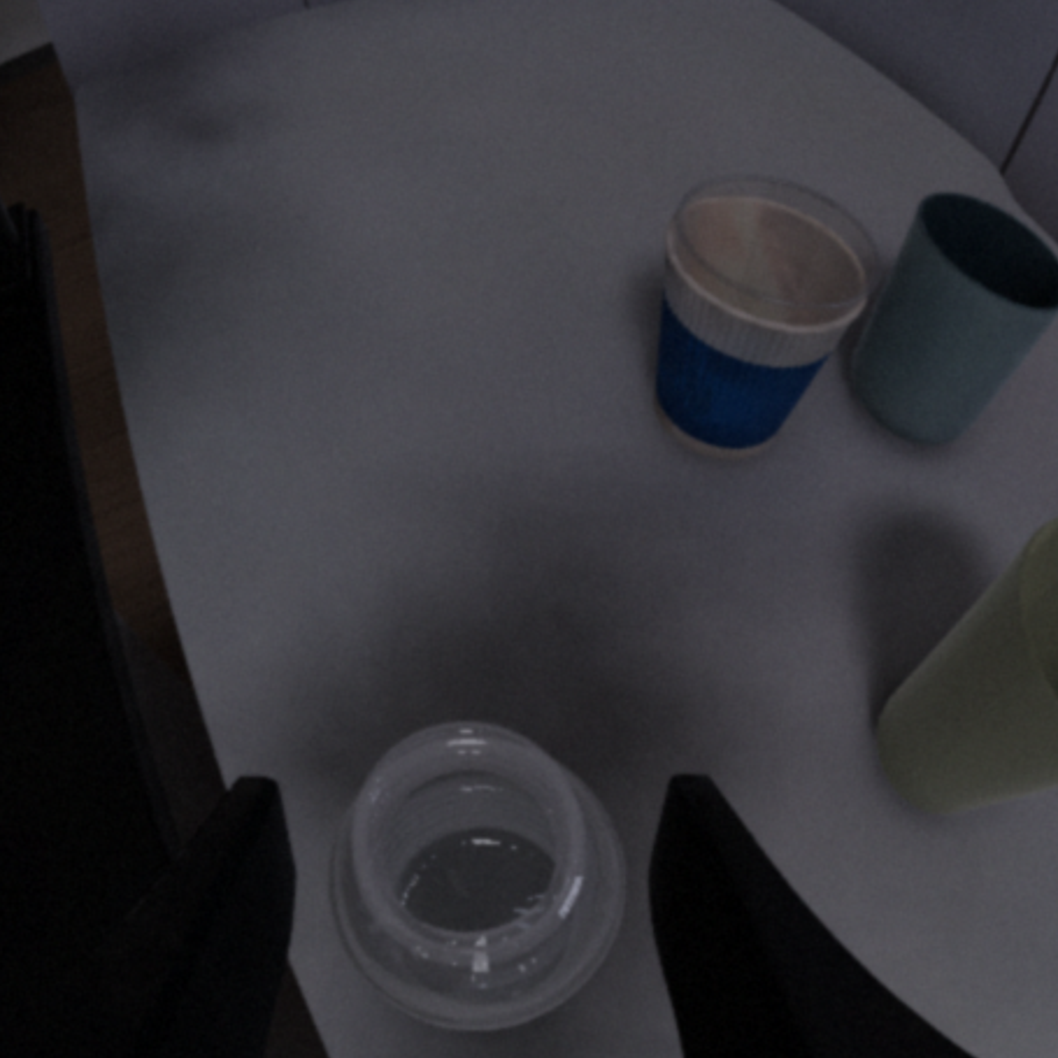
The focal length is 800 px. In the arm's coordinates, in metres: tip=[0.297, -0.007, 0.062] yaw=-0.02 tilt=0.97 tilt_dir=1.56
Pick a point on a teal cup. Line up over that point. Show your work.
Teal cup: pixel (905, 363)
Going straight down, the gripper lands at: (480, 884)
Gap right in the picture ≈ 0.175 m
Gap up in the picture ≈ 0.203 m
Picture right, in the arm's axes = (cos(yaw), sin(yaw)) = (cos(-0.02), sin(-0.02)) = (1.000, -0.020)
Picture up, in the arm's axes = (-sin(yaw), cos(yaw)) = (0.020, 1.000)
Move = gap right · picture right + gap up · picture up = 0.175 · (1.000, -0.020) + 0.203 · (0.020, 1.000) = (0.179, 0.200) m
New position = tip + move = (0.297, -0.007) + (0.179, 0.200) = (0.476, 0.193) m
Distance to move = √(0.179² + 0.200²) = 0.268 m
Lined up to begin with (within 0.02 m)? 0.268 ≥ 0.02, so no
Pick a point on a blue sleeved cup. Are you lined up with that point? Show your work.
Blue sleeved cup: pixel (715, 375)
Going straight down, the gripper lands at: (480, 884)
Gap right in the picture ≈ 0.084 m
Gap up in the picture ≈ 0.179 m
Picture right, in the arm's axes = (cos(yaw), sin(yaw)) = (cos(-0.02), sin(-0.02)) = (1.000, -0.020)
Picture up, in the arm's axes = (-sin(yaw), cos(yaw)) = (0.020, 1.000)
Move = gap right · picture right + gap up · picture up = 0.084 · (1.000, -0.020) + 0.179 · (0.020, 1.000) = (0.088, 0.177) m
New position = tip + move = (0.297, -0.007) + (0.088, 0.177) = (0.385, 0.170) m
Distance to move = √(0.088² + 0.177²) = 0.198 m
Lined up (within 0.02 m)? 0.198 ≥ 0.02, so no
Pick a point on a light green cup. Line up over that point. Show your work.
Light green cup: pixel (1031, 677)
Going straight down, the gripper lands at: (480, 884)
Gap right in the picture ≈ 0.138 m
Gap up in the picture ≈ 0.039 m
Picture right, in the arm's axes = (cos(yaw), sin(yaw)) = (cos(-0.02), sin(-0.02)) = (1.000, -0.020)
Picture up, in the arm's axes = (-sin(yaw), cos(yaw)) = (0.020, 1.000)
Move = gap right · picture right + gap up · picture up = 0.138 · (1.000, -0.020) + 0.039 · (0.020, 1.000) = (0.139, 0.036) m
New position = tip + move = (0.297, -0.007) + (0.139, 0.036) = (0.436, 0.029) m
Distance to move = √(0.139² + 0.036²) = 0.144 m
Lined up to begin with (within 0.02 m)? 0.144 ≥ 0.02, so no
